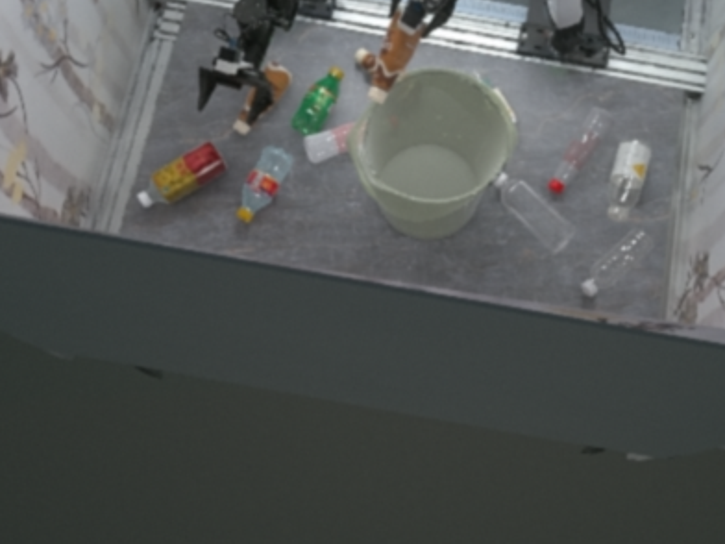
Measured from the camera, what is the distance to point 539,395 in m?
1.29

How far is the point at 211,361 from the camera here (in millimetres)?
1603

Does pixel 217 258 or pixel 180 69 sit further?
pixel 180 69

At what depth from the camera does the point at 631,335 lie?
0.84 metres

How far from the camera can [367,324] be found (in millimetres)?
1028

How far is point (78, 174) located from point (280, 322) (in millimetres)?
909

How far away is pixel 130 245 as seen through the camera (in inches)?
34.39

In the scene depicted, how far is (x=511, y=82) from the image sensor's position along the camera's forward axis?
193.2 centimetres

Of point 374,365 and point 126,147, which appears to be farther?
point 126,147

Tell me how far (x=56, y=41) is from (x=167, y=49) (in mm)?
371

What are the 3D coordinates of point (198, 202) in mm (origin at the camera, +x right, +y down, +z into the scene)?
(-332, -143, 1885)

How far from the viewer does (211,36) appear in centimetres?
198.3

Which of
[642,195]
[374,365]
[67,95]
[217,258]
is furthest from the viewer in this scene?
[642,195]

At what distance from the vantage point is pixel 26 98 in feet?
5.20

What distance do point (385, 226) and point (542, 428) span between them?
0.51 metres

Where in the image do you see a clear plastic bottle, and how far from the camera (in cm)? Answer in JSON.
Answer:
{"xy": [531, 204], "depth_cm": 179.2}

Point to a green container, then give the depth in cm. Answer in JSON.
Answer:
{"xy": [455, 128], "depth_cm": 180.1}

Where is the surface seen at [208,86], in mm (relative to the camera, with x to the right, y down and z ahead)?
(-298, -362, 1783)

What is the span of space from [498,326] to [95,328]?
0.79 m
